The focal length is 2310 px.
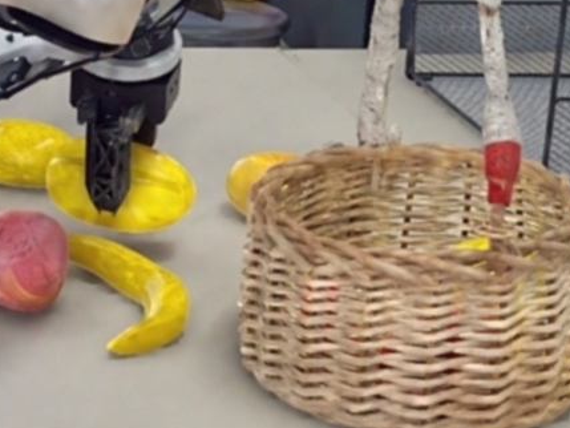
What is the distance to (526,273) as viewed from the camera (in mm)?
1213

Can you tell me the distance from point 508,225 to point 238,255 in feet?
1.06

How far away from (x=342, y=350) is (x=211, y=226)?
333mm

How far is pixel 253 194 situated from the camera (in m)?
1.28

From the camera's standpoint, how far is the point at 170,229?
152.3 centimetres

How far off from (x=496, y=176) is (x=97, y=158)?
1.041 feet

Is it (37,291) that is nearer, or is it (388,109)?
(37,291)

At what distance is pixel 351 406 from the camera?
122.2 centimetres

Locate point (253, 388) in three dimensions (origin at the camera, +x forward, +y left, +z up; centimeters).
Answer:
(127.7, 1.8, -9.7)

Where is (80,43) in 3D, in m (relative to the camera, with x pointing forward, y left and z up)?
(1.155, 0.102, 0.085)

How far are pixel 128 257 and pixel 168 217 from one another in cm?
5.6

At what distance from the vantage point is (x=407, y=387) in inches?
47.79

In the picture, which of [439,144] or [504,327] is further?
[439,144]

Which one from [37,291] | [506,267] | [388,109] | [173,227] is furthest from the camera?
[388,109]

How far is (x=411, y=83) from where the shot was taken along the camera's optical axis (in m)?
1.93

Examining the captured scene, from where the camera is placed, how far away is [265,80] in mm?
1902

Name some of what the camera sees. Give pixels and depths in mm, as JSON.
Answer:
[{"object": "yellow fruit", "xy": [31, 154], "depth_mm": 1560}, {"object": "yellow banana", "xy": [138, 339], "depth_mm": 1306}, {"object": "wicker basket", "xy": [497, 400], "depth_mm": 1217}, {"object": "pink peach", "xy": [12, 253], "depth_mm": 1326}, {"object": "black wire rack", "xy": [558, 52], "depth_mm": 1634}]

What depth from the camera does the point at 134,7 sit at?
115.7 cm
